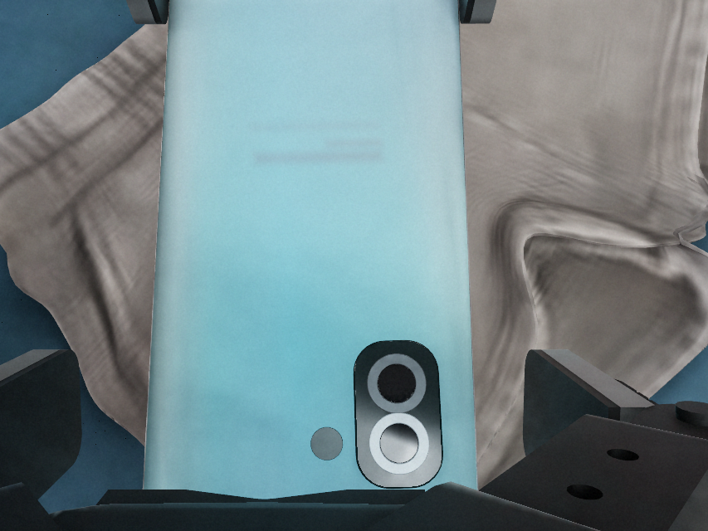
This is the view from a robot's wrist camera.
Where along the depth axis is the point at 217,52, counting from the camera? About 152 millimeters
More than 100 millimeters between the camera and the point at 555,143? Yes
What is the distance between the camera and the point at 461,372? About 139 millimeters
